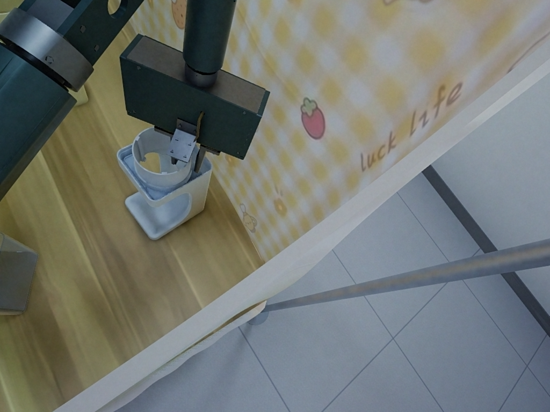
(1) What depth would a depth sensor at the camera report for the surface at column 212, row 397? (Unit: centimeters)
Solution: 117.4
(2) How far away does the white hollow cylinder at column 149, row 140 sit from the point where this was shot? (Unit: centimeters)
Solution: 47.4
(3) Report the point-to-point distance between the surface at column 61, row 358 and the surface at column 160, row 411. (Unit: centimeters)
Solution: 79.4
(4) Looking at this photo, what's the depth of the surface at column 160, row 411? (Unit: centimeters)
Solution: 111.1
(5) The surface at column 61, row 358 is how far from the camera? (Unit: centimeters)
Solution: 50.2
